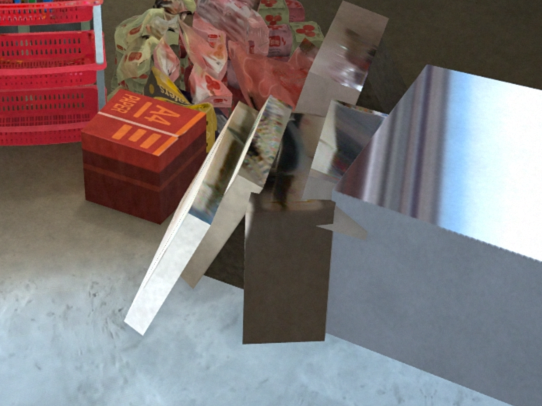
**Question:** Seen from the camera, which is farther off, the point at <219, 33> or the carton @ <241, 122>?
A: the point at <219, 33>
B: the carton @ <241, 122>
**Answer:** A

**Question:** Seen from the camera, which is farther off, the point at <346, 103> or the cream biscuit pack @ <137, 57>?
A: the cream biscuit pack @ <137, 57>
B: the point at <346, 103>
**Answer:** A

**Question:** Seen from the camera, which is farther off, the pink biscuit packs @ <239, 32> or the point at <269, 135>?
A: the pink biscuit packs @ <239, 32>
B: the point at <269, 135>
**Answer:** A

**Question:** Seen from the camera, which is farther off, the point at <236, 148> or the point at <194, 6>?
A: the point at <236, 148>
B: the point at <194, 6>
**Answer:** B

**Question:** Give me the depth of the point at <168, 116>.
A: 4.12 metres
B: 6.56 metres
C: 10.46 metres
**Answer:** A

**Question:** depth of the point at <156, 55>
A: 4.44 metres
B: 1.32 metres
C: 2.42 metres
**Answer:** A

